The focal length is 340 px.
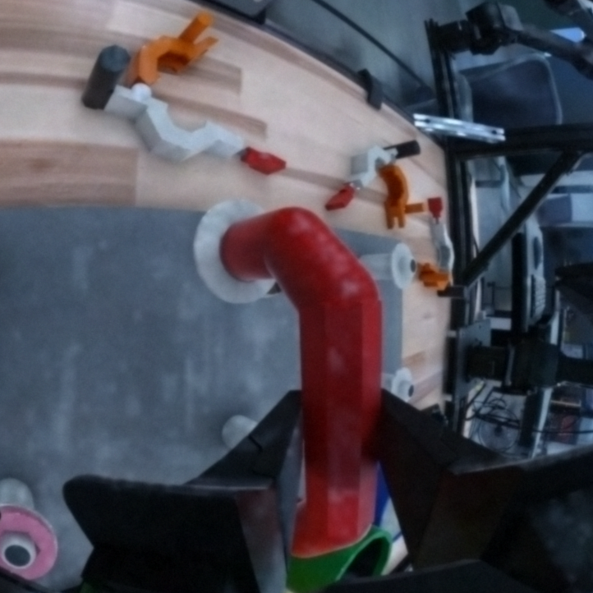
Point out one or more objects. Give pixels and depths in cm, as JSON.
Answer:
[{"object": "bent red pipe", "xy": [236, 248], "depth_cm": 11.0}, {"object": "clamp", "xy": [443, 280], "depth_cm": 40.0}]

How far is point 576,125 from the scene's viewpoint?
337 millimetres

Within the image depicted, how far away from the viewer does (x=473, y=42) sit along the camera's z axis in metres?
0.45

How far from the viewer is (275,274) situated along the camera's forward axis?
9.8 cm

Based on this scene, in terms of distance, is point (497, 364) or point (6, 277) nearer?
point (6, 277)

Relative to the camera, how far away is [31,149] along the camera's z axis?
5.25 inches

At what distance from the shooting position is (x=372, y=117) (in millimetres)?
351

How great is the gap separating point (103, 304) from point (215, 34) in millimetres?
217

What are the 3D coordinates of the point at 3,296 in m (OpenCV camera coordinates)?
(-0.138, -0.005, 0.119)

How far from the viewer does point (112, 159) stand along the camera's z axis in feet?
0.55

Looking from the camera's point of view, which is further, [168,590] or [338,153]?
[338,153]

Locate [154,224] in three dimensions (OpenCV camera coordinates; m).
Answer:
(-0.078, -0.041, 0.175)

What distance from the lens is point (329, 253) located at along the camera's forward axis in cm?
9.0

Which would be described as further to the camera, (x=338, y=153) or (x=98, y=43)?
(x=338, y=153)

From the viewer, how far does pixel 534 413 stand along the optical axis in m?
0.82

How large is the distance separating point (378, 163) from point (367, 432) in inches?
12.61

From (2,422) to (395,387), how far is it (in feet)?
0.93

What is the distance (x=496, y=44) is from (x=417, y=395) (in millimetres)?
626
